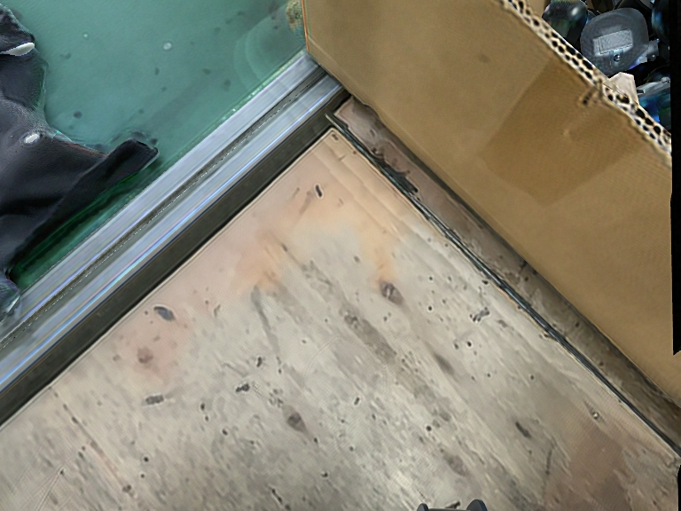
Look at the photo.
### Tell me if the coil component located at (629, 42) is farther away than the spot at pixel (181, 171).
nope

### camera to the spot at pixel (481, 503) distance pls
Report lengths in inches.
6.7 inches

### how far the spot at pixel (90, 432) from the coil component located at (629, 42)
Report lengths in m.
0.408 metres

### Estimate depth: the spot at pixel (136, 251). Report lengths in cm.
32.9 centimetres

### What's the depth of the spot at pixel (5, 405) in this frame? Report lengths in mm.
318 millimetres

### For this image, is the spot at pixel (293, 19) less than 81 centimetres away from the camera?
yep

